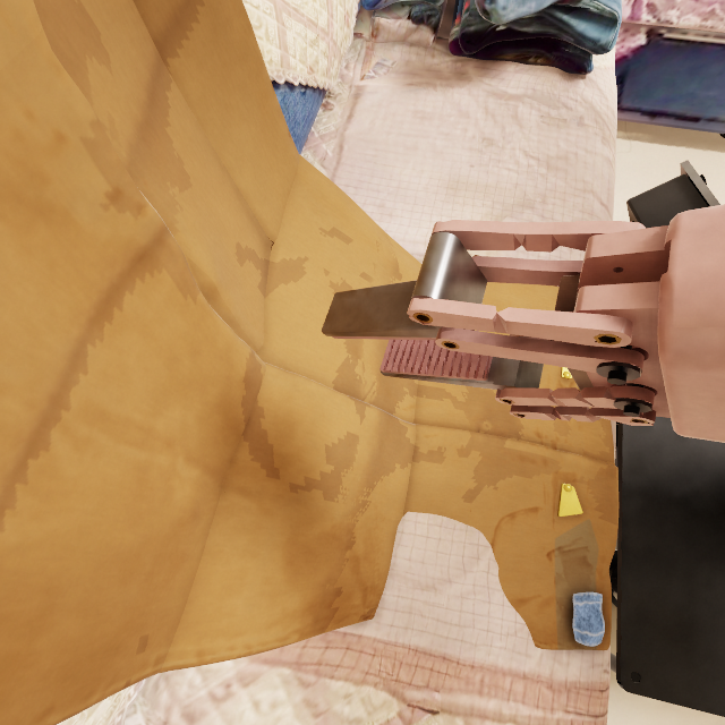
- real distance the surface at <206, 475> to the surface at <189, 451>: 35 mm
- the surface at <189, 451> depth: 261 mm
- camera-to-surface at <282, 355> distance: 382 mm
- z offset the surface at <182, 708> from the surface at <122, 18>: 227 mm
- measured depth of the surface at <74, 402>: 170 mm
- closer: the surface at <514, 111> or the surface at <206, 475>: The surface at <206, 475>
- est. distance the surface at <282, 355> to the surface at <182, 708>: 389 mm
